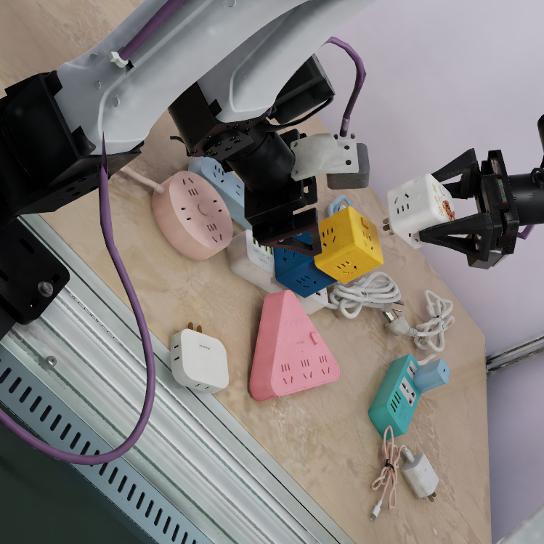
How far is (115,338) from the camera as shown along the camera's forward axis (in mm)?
699

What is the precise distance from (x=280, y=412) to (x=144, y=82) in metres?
0.469

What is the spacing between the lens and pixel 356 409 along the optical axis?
0.950m

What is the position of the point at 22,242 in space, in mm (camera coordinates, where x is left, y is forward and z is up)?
(206, 603, 25)

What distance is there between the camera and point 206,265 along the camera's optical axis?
32.72 inches

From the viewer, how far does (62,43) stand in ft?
2.630

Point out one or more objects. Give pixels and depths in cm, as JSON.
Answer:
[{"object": "white cube socket adapter", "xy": [416, 208], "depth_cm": 77.1}, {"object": "white charger plug", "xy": [419, 470], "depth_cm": 95.6}, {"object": "yellow cube socket adapter", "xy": [353, 237], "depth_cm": 81.2}, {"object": "pink triangular power strip", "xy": [279, 356], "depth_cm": 79.8}, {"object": "pink round power strip", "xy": [179, 200], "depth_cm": 79.1}, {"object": "light blue charger plug", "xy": [431, 371], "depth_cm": 103.1}]

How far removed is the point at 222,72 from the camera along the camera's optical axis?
1.778 ft

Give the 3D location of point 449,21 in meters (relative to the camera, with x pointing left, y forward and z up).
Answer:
(-0.292, 1.157, 0.411)

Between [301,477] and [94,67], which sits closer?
[94,67]

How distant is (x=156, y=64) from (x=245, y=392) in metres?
0.432

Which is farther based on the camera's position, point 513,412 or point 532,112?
point 513,412

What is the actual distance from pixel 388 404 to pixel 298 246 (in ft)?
1.001

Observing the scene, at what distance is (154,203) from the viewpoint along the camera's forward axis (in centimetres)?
79.6

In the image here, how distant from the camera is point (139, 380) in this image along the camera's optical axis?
2.237 feet

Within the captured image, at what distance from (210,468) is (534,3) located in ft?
2.878

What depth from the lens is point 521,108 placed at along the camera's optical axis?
3.967 ft

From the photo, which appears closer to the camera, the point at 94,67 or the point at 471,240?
the point at 94,67
